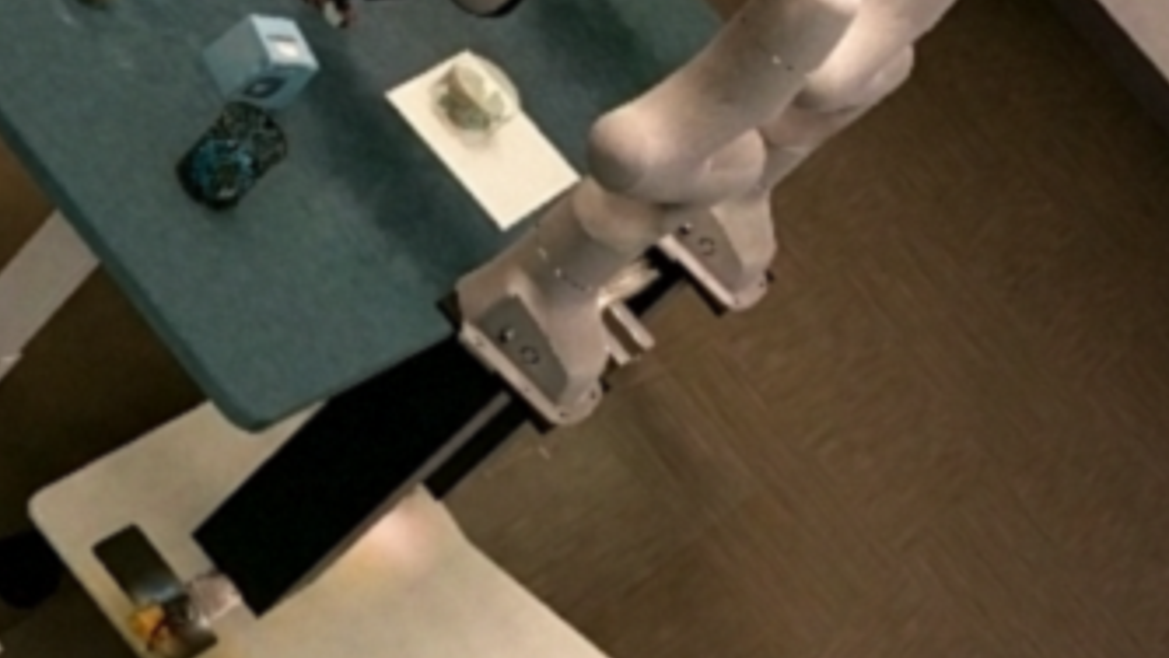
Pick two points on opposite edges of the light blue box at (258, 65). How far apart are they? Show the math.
Real size ≈ 11.9 cm
Endpoints: (221, 94), (300, 35)
Size in pixels = √((300 − 221)² + (94 − 35)²) = 99 px
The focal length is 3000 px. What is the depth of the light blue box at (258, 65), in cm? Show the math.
Distance from the camera = focal length × real size ÷ size in pixels = 3000 × 11.9 ÷ 99 = 360.6 cm
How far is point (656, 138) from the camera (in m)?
3.35
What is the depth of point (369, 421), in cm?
368.9
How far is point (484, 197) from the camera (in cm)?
378.6
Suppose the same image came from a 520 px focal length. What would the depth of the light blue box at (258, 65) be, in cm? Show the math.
Distance from the camera = focal length × real size ÷ size in pixels = 520 × 11.9 ÷ 99 = 62.5 cm
